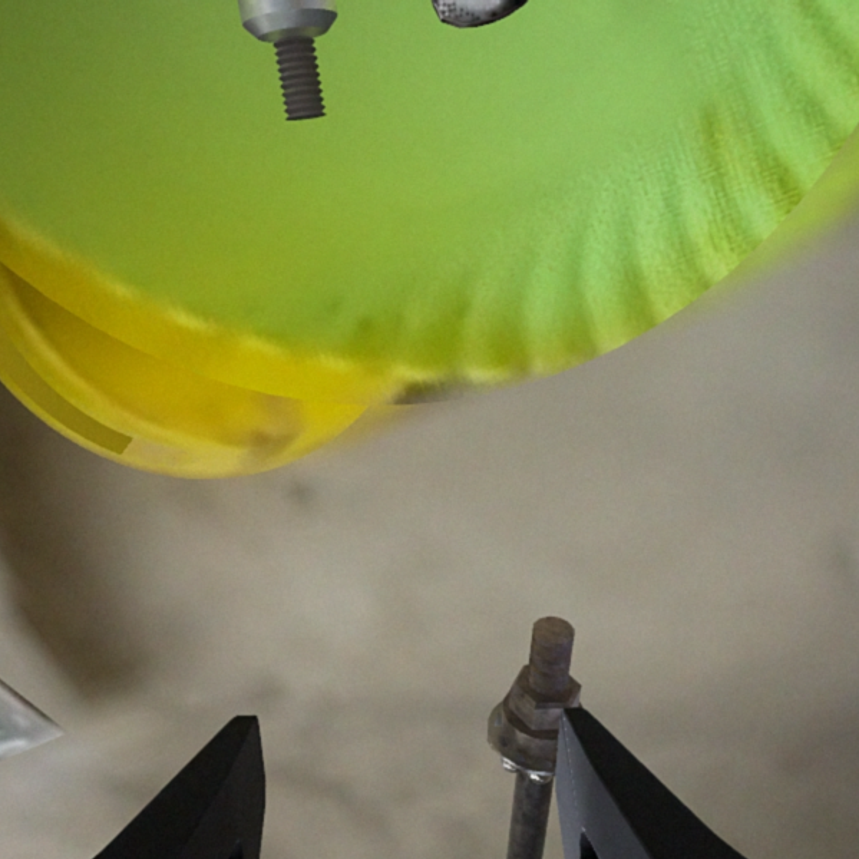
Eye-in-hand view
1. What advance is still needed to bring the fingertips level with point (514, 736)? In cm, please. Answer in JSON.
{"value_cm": 5.8}
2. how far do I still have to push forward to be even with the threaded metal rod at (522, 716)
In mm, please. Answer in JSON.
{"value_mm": 59}
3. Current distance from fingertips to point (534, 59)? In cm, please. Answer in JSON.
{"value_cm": 11.2}
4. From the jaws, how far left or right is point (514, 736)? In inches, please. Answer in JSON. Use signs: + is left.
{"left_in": -0.9}
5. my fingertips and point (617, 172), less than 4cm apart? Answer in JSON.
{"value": false}
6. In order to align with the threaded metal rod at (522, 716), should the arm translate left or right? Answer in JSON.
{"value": "right"}
